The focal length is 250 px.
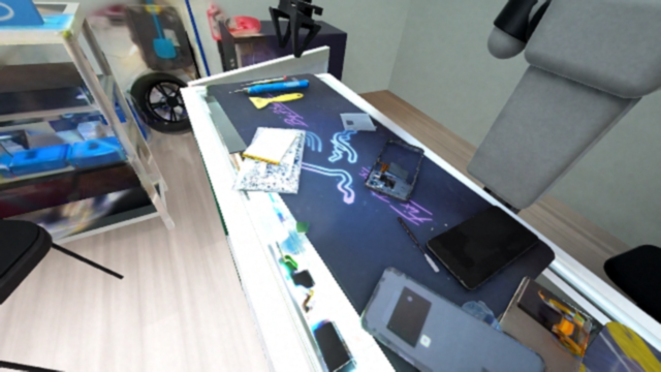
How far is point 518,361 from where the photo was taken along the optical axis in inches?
9.10

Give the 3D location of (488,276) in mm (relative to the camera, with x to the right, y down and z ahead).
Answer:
(191, 109, 303)

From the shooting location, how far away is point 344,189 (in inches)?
15.70

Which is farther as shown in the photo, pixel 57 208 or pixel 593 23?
pixel 57 208

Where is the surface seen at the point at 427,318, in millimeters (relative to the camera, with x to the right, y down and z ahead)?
(98, 134, 253)

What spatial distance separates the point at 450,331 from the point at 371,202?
7.51 inches

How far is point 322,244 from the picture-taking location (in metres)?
0.32

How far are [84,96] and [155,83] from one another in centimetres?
117.4

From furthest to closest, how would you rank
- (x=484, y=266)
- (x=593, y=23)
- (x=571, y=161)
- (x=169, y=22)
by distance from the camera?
(x=169, y=22) → (x=571, y=161) → (x=593, y=23) → (x=484, y=266)

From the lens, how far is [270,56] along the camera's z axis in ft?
6.39

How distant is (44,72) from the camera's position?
990 mm

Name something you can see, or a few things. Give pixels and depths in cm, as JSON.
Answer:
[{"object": "black screen panel", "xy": [474, 250], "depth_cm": 32.9}, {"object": "yellow plastic scraper", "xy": [258, 101], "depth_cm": 57.1}, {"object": "white battery", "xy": [268, 152], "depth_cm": 42.5}, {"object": "bubble wrap envelope", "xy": [257, 181], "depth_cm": 38.1}, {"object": "grey phone back cover", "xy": [437, 331], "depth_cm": 24.7}, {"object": "phone midframe", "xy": [398, 189], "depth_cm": 40.7}]

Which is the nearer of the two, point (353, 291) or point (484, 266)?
point (353, 291)

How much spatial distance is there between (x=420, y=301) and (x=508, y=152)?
0.47m

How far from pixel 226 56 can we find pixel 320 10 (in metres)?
1.96

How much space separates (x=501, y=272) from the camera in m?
0.32

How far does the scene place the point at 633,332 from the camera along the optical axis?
0.28 meters

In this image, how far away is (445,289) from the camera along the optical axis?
0.966 ft
